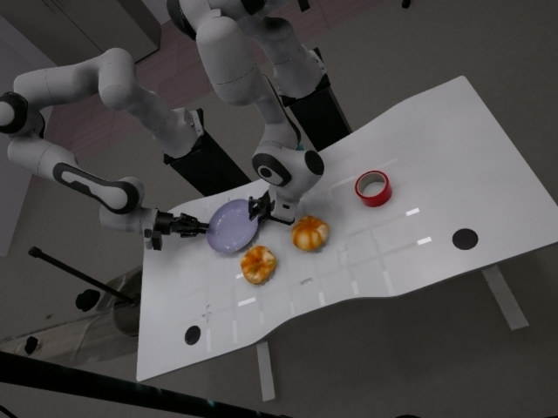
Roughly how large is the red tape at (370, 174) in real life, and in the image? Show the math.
Real size ≈ 10.6 cm
Edge pixels: (365, 172), (381, 205)
Apparent size = √((381 - 365)² + (205 - 172)²) = 37 px
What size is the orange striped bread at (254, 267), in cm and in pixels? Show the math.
Real size ≈ 10.5 cm
Edge pixels: (245, 277), (270, 251)
Apparent size = √((270 - 245)² + (277 - 251)²) = 36 px
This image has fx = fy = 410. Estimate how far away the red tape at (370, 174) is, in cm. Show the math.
Distance from the camera = focal length × real size / apparent size = 410 × 10.6 / 37 = 117.5 cm
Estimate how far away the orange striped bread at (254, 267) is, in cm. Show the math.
Distance from the camera = focal length × real size / apparent size = 410 × 10.5 / 36 = 119.6 cm
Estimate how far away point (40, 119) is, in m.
1.308
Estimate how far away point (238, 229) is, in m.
1.351
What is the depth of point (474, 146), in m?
1.119
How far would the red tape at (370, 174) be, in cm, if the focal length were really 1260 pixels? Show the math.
Distance from the camera = focal length × real size / apparent size = 1260 × 10.6 / 37 = 361.0 cm
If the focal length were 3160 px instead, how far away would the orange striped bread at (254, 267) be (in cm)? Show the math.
Distance from the camera = focal length × real size / apparent size = 3160 × 10.5 / 36 = 921.7 cm
